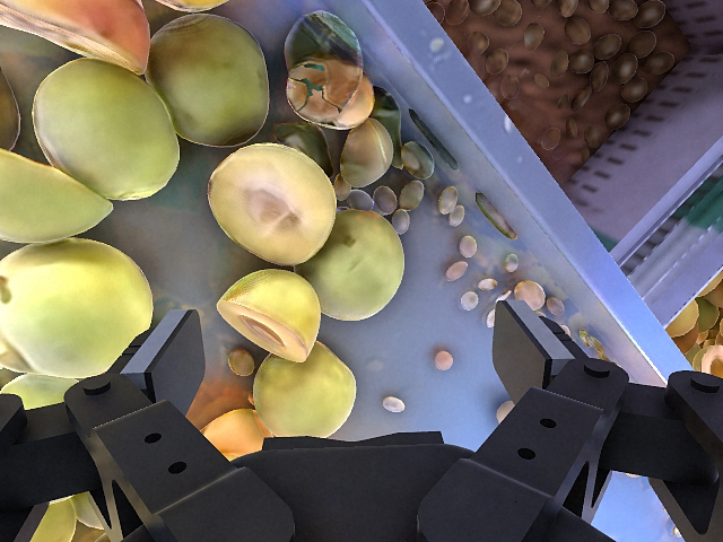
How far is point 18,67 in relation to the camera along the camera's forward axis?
21.4cm

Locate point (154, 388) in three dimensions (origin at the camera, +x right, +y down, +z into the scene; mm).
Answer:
(-45, 25, 110)

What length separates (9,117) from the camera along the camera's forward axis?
21.4 cm

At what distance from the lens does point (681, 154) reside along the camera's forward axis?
0.458 metres

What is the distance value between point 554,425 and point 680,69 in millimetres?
574

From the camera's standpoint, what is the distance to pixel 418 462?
8.1cm

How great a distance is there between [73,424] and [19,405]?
11mm

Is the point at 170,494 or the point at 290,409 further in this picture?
the point at 290,409

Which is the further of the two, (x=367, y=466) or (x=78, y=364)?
(x=78, y=364)

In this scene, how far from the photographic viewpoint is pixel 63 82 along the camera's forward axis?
19.4cm

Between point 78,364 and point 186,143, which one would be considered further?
point 186,143

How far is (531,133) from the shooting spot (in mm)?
523

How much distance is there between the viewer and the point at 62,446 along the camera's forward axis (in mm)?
96

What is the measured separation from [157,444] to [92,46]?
16.3cm

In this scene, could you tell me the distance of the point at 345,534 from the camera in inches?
2.68

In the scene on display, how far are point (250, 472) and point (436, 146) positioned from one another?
0.715 ft

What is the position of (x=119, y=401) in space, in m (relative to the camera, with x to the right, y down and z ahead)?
(-0.046, 0.025, 0.097)
